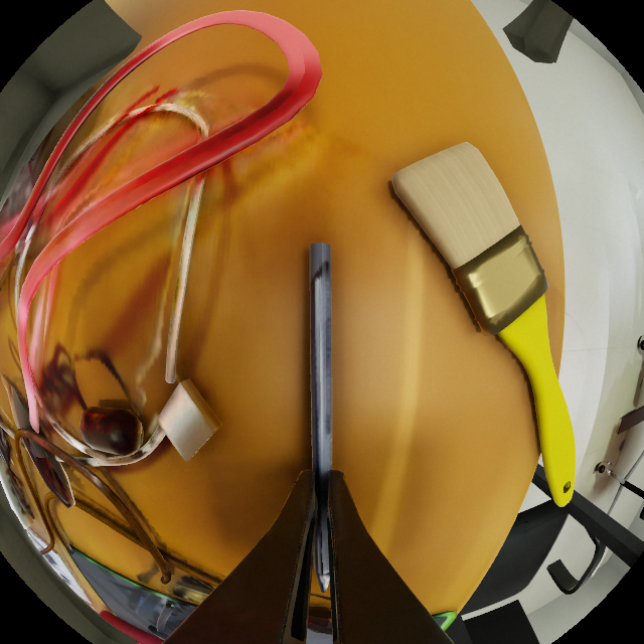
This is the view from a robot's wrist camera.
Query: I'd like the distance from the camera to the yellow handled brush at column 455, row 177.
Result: ~76 millimetres
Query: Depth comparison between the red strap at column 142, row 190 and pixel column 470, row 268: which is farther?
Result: pixel column 470, row 268
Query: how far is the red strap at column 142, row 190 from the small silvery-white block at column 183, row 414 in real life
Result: ~74 millimetres
